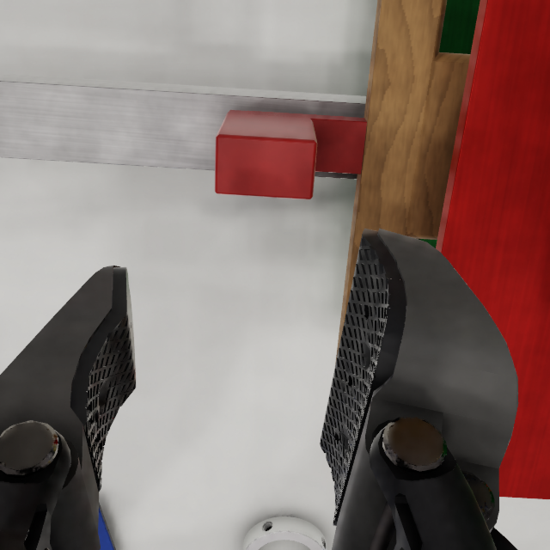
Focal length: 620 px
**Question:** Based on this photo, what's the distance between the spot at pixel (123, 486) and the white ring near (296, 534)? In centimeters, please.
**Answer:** 9.9

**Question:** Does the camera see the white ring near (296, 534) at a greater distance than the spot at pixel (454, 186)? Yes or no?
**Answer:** yes

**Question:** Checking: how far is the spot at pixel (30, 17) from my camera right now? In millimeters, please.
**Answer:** 243

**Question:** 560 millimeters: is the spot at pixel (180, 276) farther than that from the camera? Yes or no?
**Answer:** no

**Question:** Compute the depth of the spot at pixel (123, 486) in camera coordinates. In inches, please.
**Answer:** 13.5

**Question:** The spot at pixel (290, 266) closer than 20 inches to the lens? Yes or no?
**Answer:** yes

